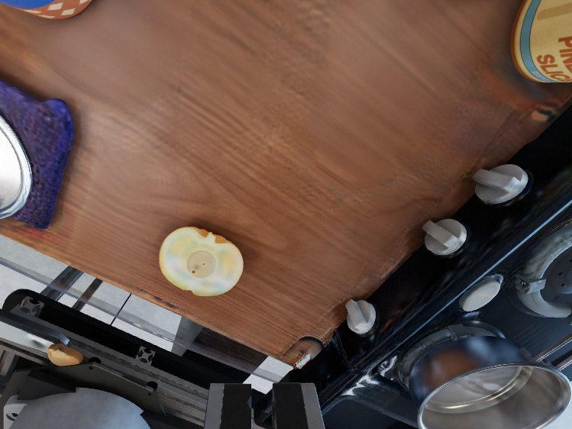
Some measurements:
Between the spot at column 527, row 110 and the white stove button near column 484, row 287, what's the distance?
Around 12.3 cm.

Identify the one closer to the camera: the spot at column 85, row 27 or the spot at column 565, row 251.
The spot at column 85, row 27.

Tell me how far it is between the stove knob near column 438, row 238 and the spot at column 118, row 18.
Around 25.5 cm.

Compare the depth of the white stove button near column 484, row 287 and the spot at column 143, row 53; which is closer to the camera?
The spot at column 143, row 53.

